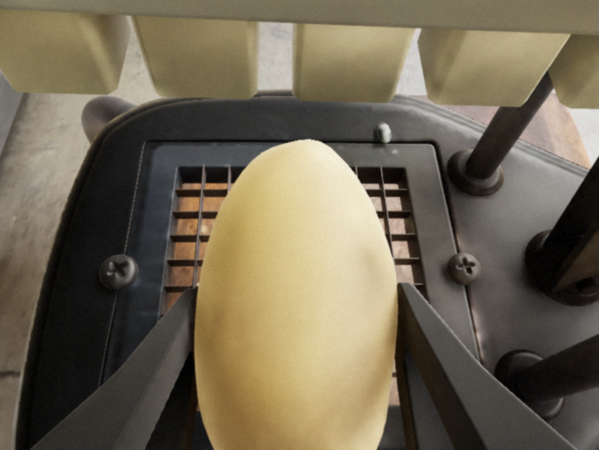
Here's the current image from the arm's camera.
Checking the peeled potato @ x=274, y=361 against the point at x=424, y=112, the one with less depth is the peeled potato @ x=274, y=361.
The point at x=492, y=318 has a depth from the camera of 16 cm.
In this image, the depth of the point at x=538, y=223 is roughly 18 cm.
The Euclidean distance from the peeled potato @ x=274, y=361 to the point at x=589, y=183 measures 11 cm.
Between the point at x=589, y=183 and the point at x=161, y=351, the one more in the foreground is the point at x=161, y=351.
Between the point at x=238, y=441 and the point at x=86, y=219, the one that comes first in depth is the point at x=238, y=441.
